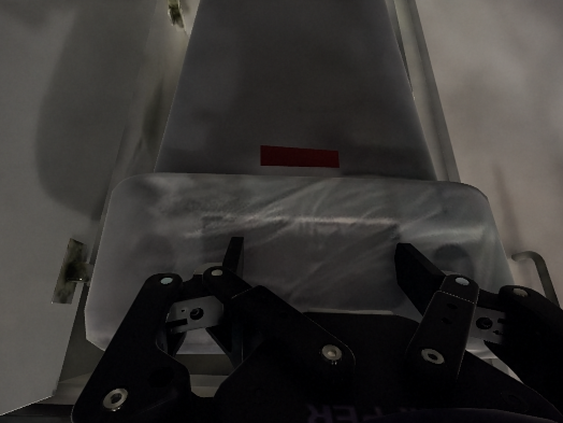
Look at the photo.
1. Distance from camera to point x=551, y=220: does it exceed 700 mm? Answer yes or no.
No.
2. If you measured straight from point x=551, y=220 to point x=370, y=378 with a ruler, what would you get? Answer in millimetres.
395 mm.
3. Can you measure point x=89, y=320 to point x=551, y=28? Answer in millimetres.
711 mm.
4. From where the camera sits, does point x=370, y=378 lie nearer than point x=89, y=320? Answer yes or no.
Yes.
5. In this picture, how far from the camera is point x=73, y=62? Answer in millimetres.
256 mm.
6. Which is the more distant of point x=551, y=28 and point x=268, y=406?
Point x=551, y=28.
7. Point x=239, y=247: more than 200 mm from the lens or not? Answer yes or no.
No.
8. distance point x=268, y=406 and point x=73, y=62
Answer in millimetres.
332 mm.
